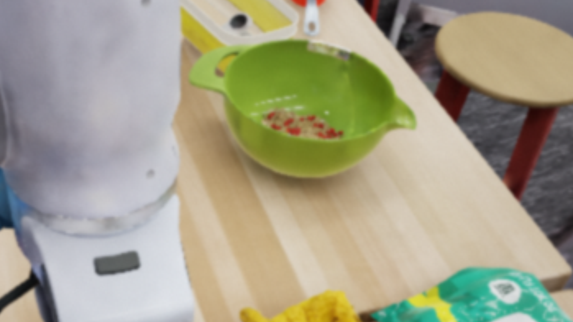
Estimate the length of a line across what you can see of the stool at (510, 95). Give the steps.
Actual span: about 29.2 cm
Edge pixels: (435, 46), (553, 124)
Span in the image = sqrt((553 - 435)^2 + (124 - 46)^2) = 141 px
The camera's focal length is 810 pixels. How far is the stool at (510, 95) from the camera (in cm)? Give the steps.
Distance = focal length * actual span / span in the image = 810 * 29.2 / 141 = 167.7 cm
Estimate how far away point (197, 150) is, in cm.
92.2
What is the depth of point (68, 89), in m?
0.33
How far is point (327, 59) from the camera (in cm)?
94.7
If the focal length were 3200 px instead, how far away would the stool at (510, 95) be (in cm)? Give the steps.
Distance = focal length * actual span / span in the image = 3200 * 29.2 / 141 = 662.7 cm
